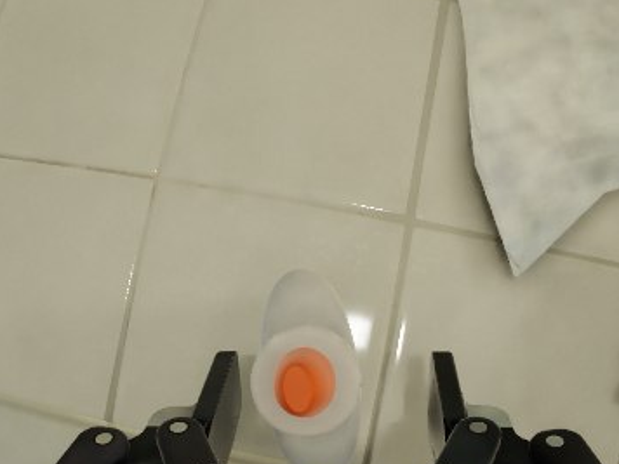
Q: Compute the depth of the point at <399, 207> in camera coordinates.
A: 10.8 inches.
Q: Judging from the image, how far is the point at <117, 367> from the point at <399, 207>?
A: 5.4 inches.
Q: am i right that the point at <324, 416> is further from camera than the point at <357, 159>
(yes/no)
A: No.
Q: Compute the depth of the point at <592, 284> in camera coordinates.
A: 10.4 inches.
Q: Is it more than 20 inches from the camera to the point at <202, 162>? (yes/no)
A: No.
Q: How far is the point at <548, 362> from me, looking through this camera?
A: 10.2 inches.
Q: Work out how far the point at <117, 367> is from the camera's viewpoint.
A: 10.6 inches.
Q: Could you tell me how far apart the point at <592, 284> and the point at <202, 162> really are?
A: 7.0 inches.
